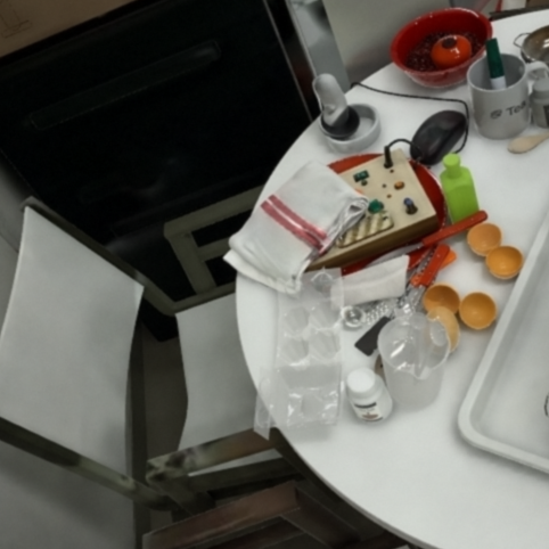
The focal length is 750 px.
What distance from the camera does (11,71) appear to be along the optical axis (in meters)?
1.381

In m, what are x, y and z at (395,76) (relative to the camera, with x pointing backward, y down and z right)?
(-1.275, -0.338, 0.207)

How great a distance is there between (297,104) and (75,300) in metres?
0.596

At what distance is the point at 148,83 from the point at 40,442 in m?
0.691

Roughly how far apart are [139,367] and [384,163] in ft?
3.702

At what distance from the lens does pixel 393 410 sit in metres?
0.915

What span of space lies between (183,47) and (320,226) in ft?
1.872

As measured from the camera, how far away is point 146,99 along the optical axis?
4.816 feet

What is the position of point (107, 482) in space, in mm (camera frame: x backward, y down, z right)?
(-1255, 344, -276)

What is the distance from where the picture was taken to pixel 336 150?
3.963 ft

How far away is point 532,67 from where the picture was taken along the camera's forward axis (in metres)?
1.057

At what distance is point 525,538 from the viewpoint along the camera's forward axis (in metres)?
0.784

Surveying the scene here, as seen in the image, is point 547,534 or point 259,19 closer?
point 547,534

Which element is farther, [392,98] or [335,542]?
[392,98]

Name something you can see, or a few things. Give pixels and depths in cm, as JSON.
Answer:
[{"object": "white towel", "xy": [291, 222], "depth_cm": 105.9}, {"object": "beige box", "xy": [414, 213], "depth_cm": 101.4}, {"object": "clear plastic egg carton", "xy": [281, 393], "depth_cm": 94.1}, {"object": "chair", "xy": [83, 354], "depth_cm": 132.6}, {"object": "printed mug", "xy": [515, 109], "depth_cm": 106.4}]

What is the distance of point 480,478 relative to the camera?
2.735 ft

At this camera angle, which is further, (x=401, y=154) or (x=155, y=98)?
(x=155, y=98)

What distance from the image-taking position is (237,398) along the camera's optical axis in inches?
56.49
